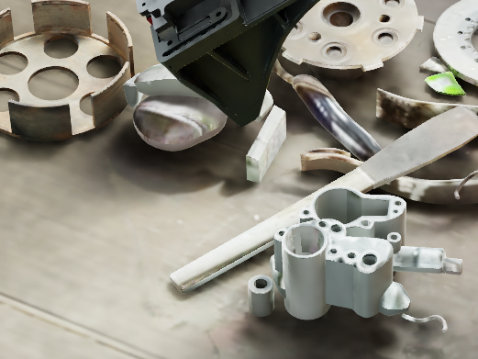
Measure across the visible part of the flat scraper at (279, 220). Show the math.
Real size ≈ 24.3 cm
Opposite edges: (169, 279), (477, 116)
Size in pixels = √((477 − 169)² + (279 − 116)²) = 348 px
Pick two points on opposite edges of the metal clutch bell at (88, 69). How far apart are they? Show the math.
Real size ≈ 7.9 cm
Opposite edges: (25, 69), (133, 69)
Size in pixels = 133 − 25 = 108 px
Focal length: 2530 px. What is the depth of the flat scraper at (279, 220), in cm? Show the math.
Depth = focal length × real size / size in pixels = 2530 × 24.3 / 348 = 176.7 cm
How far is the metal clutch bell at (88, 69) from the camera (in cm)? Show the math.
Depth = focal length × real size / size in pixels = 2530 × 7.9 / 108 = 185.1 cm
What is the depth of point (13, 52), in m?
1.810
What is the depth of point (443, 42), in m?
1.806
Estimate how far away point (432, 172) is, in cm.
172.4
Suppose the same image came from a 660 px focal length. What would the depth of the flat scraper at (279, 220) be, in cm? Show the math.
Depth = focal length × real size / size in pixels = 660 × 24.3 / 348 = 46.1 cm
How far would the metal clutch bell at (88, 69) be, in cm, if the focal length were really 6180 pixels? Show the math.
Depth = focal length × real size / size in pixels = 6180 × 7.9 / 108 = 452.1 cm
